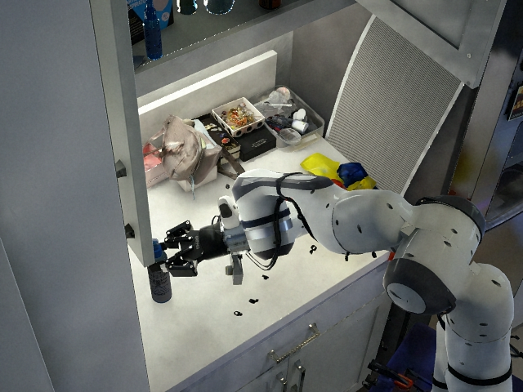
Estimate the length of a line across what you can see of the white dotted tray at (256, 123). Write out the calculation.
True span ~ 11.4 cm
Opposite edges: (221, 124), (257, 109)
Apparent span = sqrt((257 - 221)**2 + (124 - 109)**2) = 39 px
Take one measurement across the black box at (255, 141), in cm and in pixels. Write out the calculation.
True span ~ 7.0 cm
Opposite edges: (251, 131), (260, 154)
Apparent span = sqrt((260 - 251)**2 + (154 - 131)**2) = 25 px
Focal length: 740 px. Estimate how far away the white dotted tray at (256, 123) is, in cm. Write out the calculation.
Depth = focal length * true span / apparent span = 740 * 11.4 / 39 = 216.3 cm
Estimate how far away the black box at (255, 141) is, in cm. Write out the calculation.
Depth = focal length * true span / apparent span = 740 * 7.0 / 25 = 207.2 cm
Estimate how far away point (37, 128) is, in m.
0.80
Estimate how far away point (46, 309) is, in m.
1.01
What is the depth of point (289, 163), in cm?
203.6
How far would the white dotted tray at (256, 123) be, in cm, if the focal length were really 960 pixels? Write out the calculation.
Depth = focal length * true span / apparent span = 960 * 11.4 / 39 = 280.6 cm
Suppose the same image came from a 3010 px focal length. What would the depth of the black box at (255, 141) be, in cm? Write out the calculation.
Depth = focal length * true span / apparent span = 3010 * 7.0 / 25 = 842.8 cm
